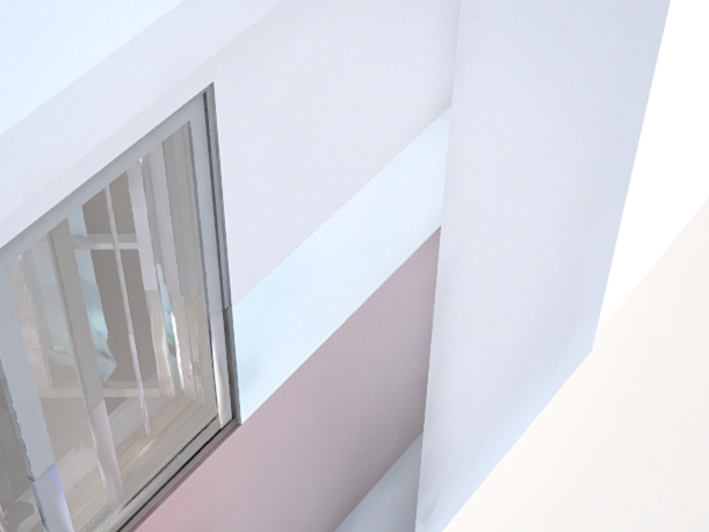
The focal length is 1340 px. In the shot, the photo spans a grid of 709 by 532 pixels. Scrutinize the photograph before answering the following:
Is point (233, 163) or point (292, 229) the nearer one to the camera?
point (233, 163)

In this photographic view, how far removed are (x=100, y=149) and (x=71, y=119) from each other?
19.33 inches

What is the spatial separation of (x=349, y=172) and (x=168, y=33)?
1346 millimetres

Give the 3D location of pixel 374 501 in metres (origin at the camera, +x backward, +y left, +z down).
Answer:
(-4.857, -0.071, 0.851)

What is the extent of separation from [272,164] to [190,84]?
18.27 inches

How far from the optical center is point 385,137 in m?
3.570

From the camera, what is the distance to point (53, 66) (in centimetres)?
205.3

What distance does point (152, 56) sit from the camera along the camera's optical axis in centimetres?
217.0

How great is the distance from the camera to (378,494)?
15.958ft

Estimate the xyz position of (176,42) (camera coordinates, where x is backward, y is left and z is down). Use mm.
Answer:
(-2210, 294, -370)

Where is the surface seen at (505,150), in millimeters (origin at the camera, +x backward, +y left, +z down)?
(-4336, -482, -370)

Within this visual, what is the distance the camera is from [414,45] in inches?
136.45

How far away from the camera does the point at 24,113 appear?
1977 mm

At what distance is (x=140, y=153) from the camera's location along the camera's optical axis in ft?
8.891

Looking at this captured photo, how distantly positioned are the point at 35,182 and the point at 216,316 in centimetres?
126.1

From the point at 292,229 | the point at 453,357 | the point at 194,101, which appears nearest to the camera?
the point at 194,101

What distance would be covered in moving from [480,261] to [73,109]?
272.0 cm

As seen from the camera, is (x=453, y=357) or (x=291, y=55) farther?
(x=453, y=357)

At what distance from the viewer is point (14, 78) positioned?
2033 millimetres

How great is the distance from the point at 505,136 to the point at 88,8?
2.309 metres

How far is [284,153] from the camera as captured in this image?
3159 mm

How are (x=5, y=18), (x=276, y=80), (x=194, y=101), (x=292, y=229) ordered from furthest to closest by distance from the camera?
(x=292, y=229) → (x=276, y=80) → (x=194, y=101) → (x=5, y=18)

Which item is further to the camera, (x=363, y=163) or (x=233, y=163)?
(x=363, y=163)
